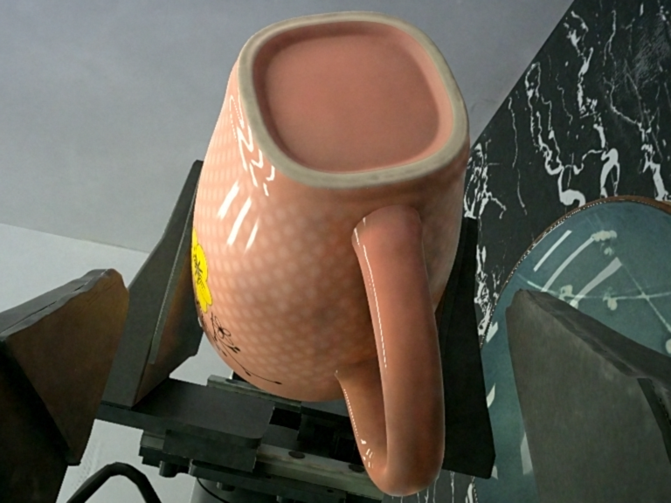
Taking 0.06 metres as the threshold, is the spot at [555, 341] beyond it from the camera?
Yes
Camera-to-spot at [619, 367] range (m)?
0.098
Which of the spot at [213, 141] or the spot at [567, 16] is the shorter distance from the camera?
spot at [213, 141]
